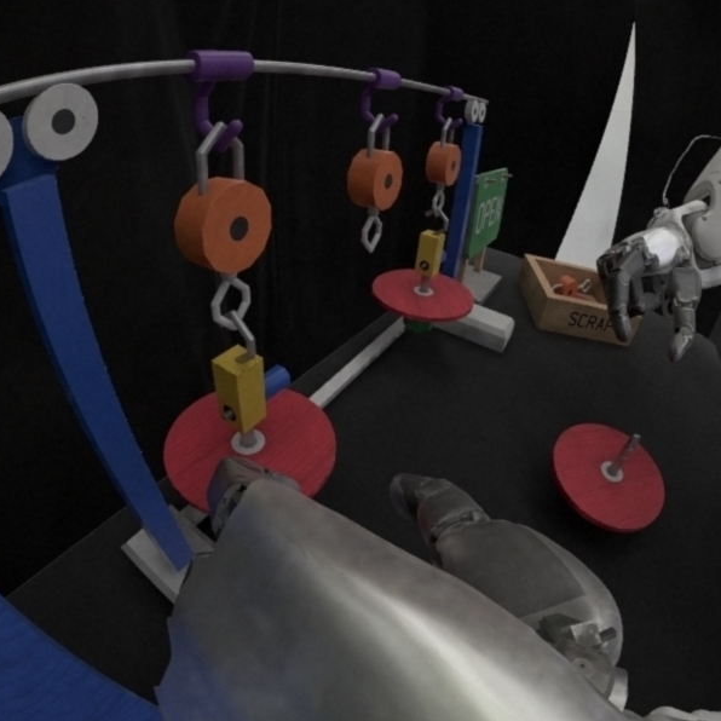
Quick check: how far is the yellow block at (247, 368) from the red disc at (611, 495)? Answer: around 0.308 metres
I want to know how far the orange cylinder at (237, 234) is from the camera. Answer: around 0.175 metres
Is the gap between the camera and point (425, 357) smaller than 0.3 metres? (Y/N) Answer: N
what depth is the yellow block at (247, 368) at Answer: around 0.222 metres
